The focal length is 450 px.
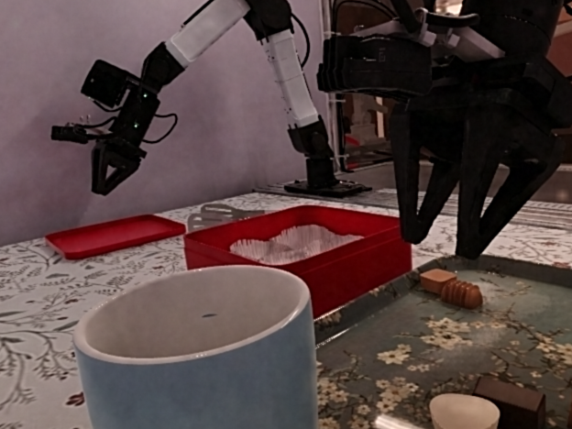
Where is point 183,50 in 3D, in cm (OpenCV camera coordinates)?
(-18.8, -30.4, 86.1)

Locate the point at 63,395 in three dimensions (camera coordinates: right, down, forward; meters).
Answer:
(-0.154, 0.126, 0.328)

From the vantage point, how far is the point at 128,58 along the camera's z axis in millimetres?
969

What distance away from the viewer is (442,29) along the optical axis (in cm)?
21.3

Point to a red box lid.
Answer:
[96, 234]

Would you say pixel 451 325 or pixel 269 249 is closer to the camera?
pixel 451 325

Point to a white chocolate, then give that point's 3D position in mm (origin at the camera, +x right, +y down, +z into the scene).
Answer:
(470, 415), at (93, 101, 221)

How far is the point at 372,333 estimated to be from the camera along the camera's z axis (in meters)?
0.350

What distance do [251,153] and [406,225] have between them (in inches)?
36.56

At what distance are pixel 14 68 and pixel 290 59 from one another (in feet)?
1.661

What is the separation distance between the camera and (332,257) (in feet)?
1.289

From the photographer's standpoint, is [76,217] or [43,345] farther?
[76,217]

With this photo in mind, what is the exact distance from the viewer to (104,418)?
141 millimetres

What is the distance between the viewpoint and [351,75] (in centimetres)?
20.1

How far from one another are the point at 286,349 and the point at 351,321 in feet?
0.768

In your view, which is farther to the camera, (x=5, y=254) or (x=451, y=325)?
(x=5, y=254)

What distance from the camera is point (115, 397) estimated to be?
135mm

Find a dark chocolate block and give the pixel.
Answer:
(527, 421)

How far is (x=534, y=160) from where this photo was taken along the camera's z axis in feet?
0.770

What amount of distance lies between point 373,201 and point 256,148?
0.415m
